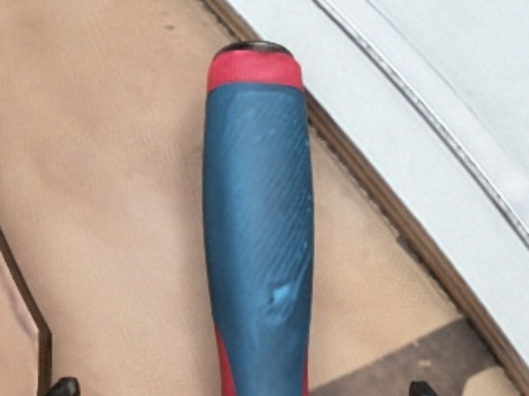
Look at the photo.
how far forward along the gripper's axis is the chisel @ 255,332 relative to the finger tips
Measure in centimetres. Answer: around 2.4 cm
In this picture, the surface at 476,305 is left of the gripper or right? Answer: right
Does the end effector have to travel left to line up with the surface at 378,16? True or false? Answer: false
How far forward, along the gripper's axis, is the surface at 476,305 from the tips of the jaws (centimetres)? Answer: around 4.6 cm
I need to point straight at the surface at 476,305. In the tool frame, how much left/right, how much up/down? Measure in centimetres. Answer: 7.9 cm to the right / 1.9 cm down
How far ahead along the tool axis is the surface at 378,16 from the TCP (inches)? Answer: around 4.9 in
